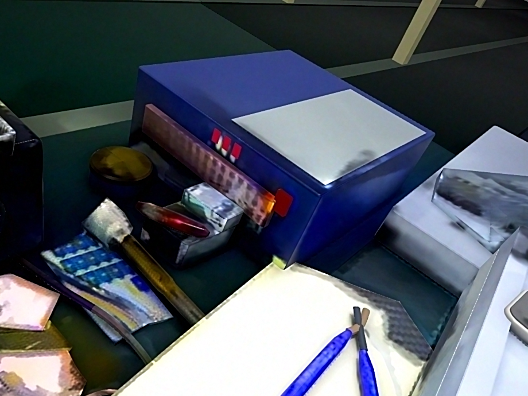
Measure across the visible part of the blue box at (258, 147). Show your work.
Actual size ≈ 28.1 cm
Opposite edges: (137, 78), (372, 213)
Apparent size = √((372 - 137)² + (213 - 78)²) = 271 px
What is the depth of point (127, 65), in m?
0.644
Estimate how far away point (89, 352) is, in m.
0.291
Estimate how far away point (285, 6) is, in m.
1.194
